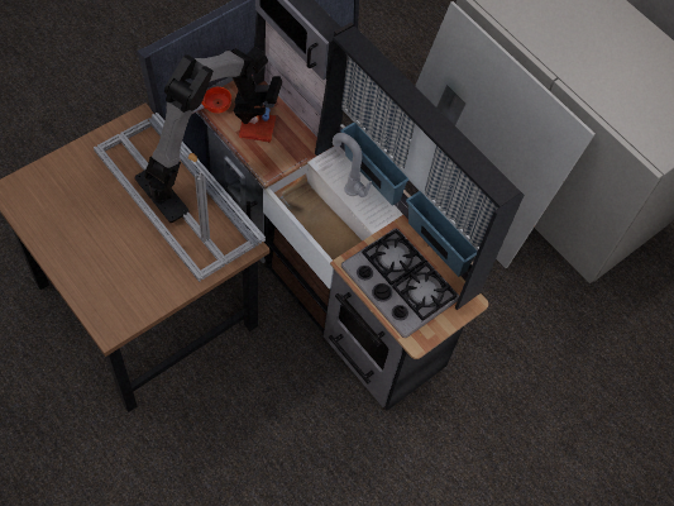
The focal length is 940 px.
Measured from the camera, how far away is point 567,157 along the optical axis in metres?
3.019

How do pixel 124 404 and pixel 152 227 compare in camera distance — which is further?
pixel 124 404

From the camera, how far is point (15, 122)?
361.2cm

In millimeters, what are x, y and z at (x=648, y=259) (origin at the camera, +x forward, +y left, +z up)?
(3515, -1167, -26)

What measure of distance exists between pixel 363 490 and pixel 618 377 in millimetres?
988

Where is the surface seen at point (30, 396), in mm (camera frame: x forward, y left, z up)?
(3084, 991, -465)

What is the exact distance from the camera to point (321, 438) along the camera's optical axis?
308.3 cm

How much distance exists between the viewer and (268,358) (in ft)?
10.526

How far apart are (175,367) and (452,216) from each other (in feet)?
3.694

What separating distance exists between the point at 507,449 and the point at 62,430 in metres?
1.444

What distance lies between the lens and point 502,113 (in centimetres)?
315.6

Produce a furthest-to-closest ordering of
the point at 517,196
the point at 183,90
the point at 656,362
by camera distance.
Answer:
the point at 656,362
the point at 183,90
the point at 517,196

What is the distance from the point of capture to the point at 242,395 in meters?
3.137

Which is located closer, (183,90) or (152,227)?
(183,90)

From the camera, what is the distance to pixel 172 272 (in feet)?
9.026

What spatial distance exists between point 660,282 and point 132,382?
1.929m

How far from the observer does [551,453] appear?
3.113 meters
